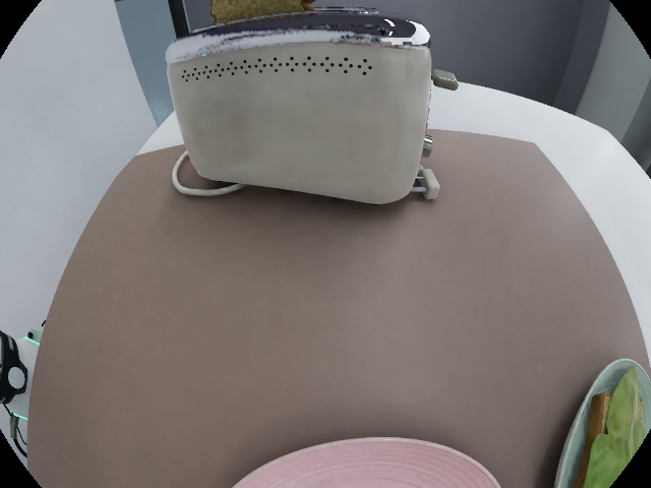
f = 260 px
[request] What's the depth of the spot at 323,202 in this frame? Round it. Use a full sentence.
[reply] Seen from the camera, the spot at 323,202 lies at a depth of 27 cm.
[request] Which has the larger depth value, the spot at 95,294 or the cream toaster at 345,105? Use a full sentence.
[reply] For the spot at 95,294 versus the cream toaster at 345,105, the deeper object is the spot at 95,294.
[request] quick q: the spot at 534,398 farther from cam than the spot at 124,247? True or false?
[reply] false
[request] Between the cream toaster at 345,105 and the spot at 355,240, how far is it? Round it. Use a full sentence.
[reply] The 3D distance between the spot at 355,240 and the cream toaster at 345,105 comes to 12 cm.
